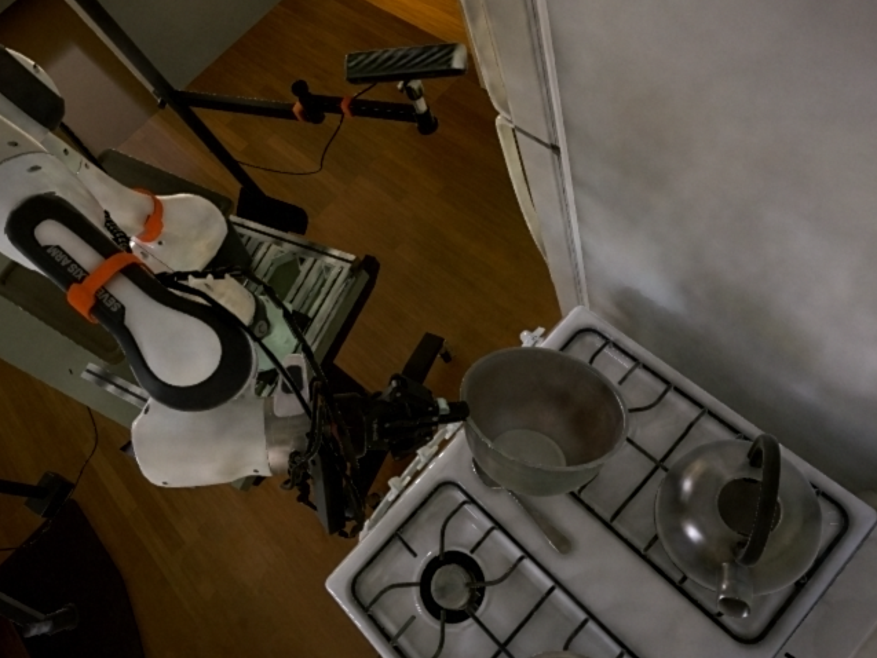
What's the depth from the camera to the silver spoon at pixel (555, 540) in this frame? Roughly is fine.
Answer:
about 0.84 metres
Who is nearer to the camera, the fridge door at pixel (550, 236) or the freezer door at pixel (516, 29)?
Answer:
the freezer door
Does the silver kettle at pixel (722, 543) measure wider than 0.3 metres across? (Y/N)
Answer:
N
